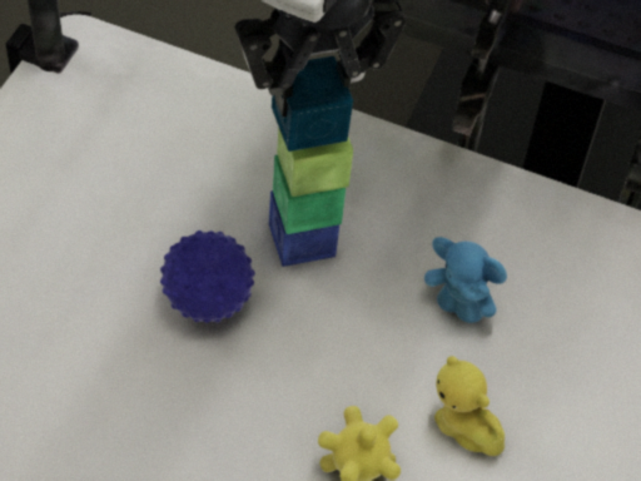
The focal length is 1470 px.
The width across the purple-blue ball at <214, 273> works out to 0.08 m.
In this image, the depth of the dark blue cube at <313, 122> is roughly 1.24 m.
